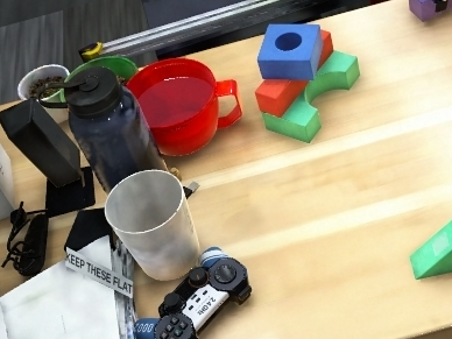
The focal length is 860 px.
Input: For my lab report, what is the width of the translucent cup at (x=162, y=231)? Use centimetres. Leave out the unit.
Output: 8.7
Input: Give me the range from the camera to the red cup at (x=190, y=117). Use centimetres. Leave out the unit.
Output: 121.9
Input: How far away from the viewer does the long red block at (x=282, y=97) sit? Use centimetres. Leave out the unit.
Output: 119.0
Input: Along whichever side is longest, how long is the translucent cup at (x=162, y=231)? Use centimetres. Leave out the unit.
Output: 14.3
